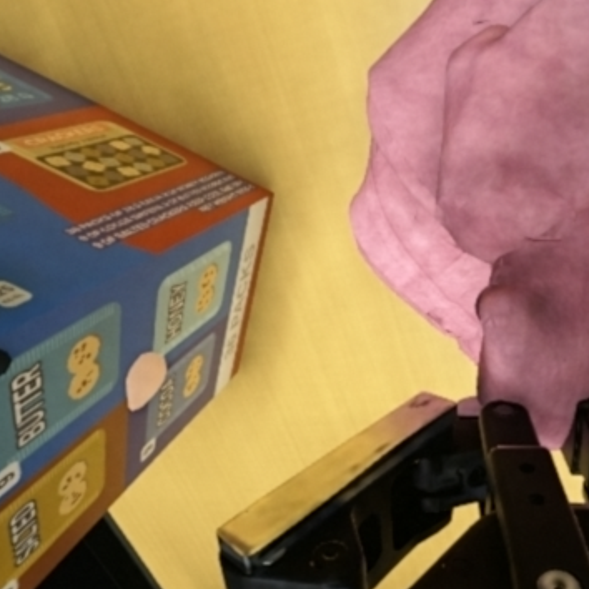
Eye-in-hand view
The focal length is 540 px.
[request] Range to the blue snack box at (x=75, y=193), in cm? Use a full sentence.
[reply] Relative to the camera, the blue snack box at (x=75, y=193) sits at a depth of 28.9 cm.
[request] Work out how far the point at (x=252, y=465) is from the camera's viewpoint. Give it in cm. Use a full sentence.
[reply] From where the picture was taken, the point at (x=252, y=465) is about 47.8 cm away.
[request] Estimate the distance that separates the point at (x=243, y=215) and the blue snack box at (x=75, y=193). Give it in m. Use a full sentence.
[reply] The 3D distance between the point at (x=243, y=215) and the blue snack box at (x=75, y=193) comes to 0.080 m.
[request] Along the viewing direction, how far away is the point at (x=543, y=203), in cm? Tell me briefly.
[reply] The point at (x=543, y=203) is at a depth of 12.0 cm.
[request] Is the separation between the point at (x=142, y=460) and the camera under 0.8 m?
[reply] Yes.
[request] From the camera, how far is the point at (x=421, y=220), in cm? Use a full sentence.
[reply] The camera is separated from the point at (x=421, y=220) by 20.5 cm.
